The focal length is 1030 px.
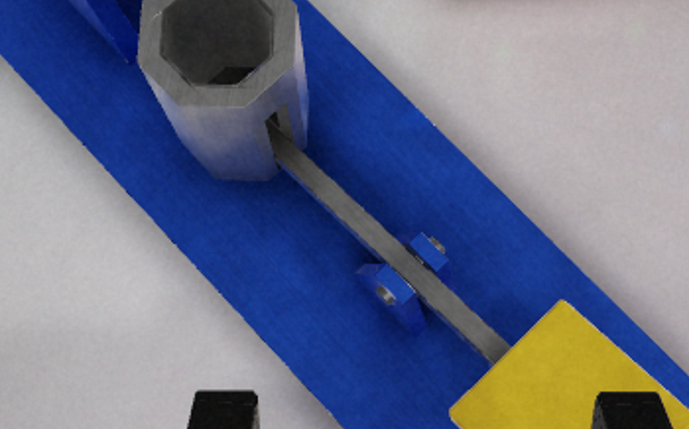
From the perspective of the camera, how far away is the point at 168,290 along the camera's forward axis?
0.960 ft

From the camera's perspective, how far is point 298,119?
0.862 ft

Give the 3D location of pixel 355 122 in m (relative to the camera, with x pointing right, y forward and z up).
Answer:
(0.003, 0.291, 0.026)

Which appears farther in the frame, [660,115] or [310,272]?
[660,115]

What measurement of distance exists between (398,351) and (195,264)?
6.0 centimetres

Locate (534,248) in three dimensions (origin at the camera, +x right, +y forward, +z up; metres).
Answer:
(0.052, 0.283, -0.009)

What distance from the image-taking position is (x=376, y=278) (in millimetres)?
252

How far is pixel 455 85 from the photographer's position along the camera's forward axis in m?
0.306

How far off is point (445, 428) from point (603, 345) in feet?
0.186

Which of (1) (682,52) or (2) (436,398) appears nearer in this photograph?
(2) (436,398)

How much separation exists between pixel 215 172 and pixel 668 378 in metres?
0.133

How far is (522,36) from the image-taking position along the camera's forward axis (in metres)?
0.309

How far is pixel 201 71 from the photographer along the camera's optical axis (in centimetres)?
27.3

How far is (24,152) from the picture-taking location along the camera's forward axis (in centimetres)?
30.2

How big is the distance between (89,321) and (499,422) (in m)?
0.123

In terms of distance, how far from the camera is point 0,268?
11.60 inches

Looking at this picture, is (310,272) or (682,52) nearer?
(310,272)
